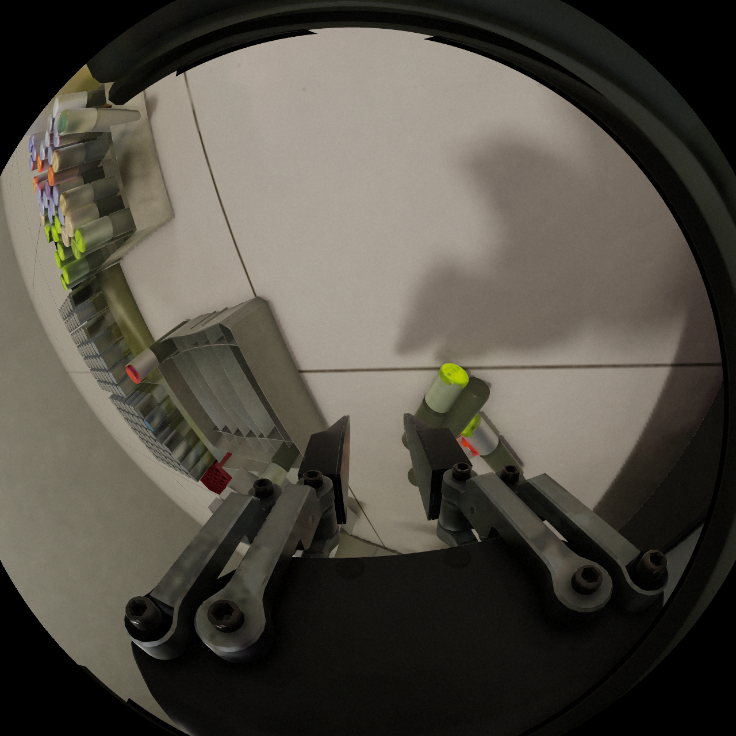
What's the distance between the gripper's fingertips and the vial at (448,379)? No need to be exact. Tell me briefly. Something like 5 cm.
What's the distance between the gripper's fingertips and the grey grid organizer tray at (235,353)? No need to be exact. Tell me briefly. Something like 12 cm.
What's the distance between the gripper's fingertips and the spot at pixel (119,312)? No need to be exact. Tell me briefly. Something like 32 cm.
What's the distance between the gripper's fingertips and the spot at pixel (106,317)? No need to be exact. Tell me briefly. Something like 33 cm.
